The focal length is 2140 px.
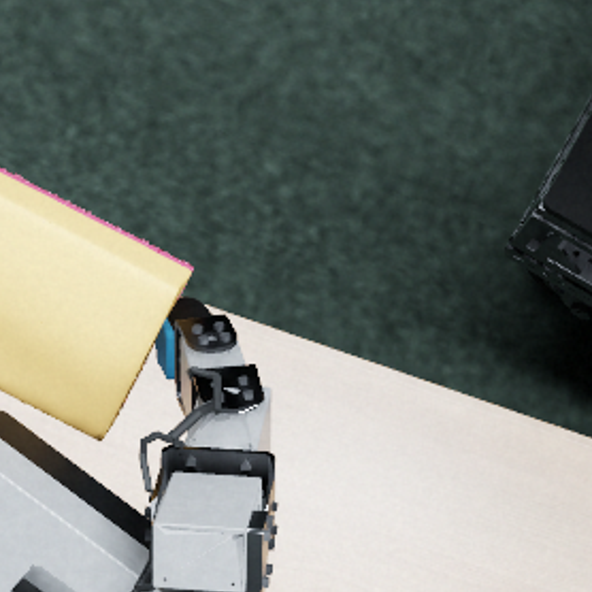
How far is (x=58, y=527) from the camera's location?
0.689m

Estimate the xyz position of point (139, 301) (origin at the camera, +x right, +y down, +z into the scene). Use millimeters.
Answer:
(-57, 2, 788)

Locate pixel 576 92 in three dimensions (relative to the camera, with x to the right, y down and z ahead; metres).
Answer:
(0.260, -0.189, 1.985)

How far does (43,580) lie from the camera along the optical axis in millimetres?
703

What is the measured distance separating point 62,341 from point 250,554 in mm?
154

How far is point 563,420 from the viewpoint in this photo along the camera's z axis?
1902mm

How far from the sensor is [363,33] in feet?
6.481

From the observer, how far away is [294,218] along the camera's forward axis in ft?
6.306

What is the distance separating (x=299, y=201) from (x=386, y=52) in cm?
16.8

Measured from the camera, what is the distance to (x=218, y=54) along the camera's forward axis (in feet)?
6.410

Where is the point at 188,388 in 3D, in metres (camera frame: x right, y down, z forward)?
(-0.039, 0.033, 0.772)

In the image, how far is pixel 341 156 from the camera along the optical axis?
76.46 inches

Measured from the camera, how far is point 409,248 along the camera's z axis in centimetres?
192.7

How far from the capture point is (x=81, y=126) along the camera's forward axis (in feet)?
6.304
